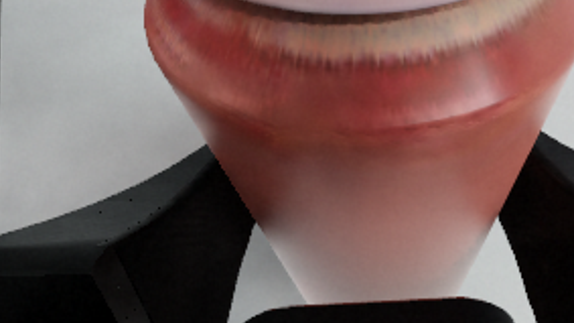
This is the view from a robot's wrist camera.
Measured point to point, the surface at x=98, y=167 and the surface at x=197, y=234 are 10.0 in apart.
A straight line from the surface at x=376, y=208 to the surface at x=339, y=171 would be 0.4 in long.
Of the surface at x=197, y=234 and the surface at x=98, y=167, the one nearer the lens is the surface at x=197, y=234.
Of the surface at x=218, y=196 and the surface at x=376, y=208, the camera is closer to the surface at x=376, y=208.
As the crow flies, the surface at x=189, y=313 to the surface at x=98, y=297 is 1.0 in.
